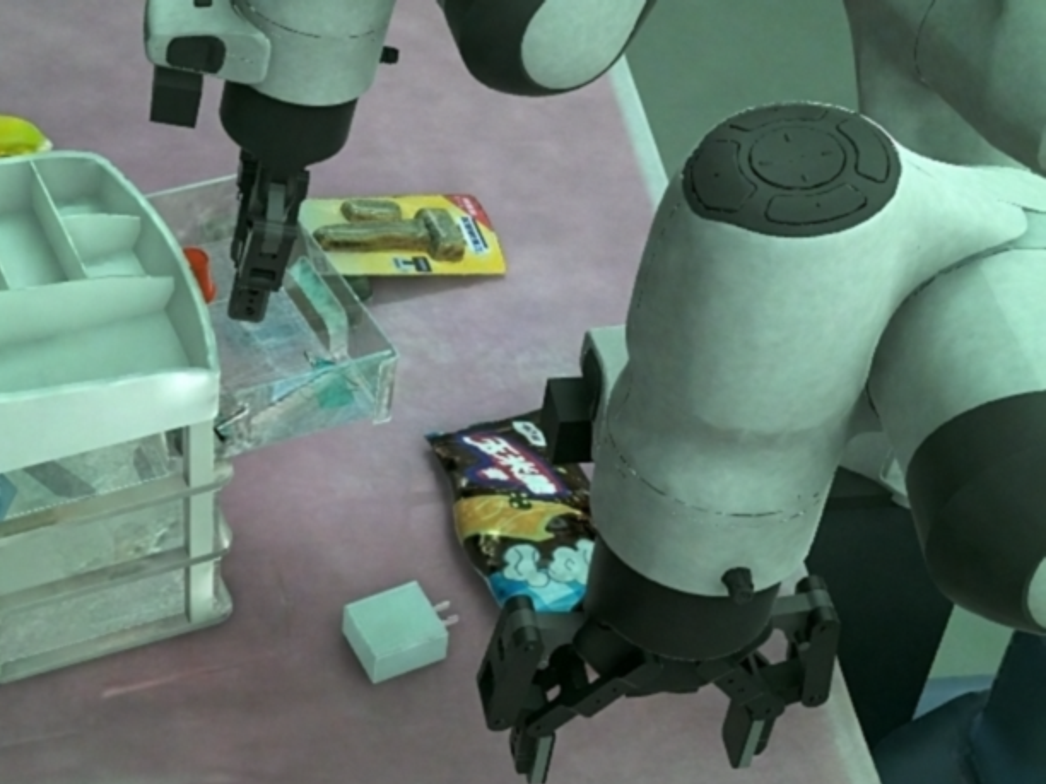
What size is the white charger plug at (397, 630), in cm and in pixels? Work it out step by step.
Physical span ≈ 5.7 cm
Edge pixels: (352, 647), (437, 616)
Span in pixels = √((437 - 352)² + (647 - 616)²) = 90 px
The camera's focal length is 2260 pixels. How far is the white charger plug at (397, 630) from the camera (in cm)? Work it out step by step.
Distance = focal length · physical span / span in pixels = 2260 · 5.7 / 90 = 143.1 cm
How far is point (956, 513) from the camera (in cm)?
73.5
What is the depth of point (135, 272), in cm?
136.7
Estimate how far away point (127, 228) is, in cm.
136.9
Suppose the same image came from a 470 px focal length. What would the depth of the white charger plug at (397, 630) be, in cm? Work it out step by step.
Distance = focal length · physical span / span in pixels = 470 · 5.7 / 90 = 29.8 cm
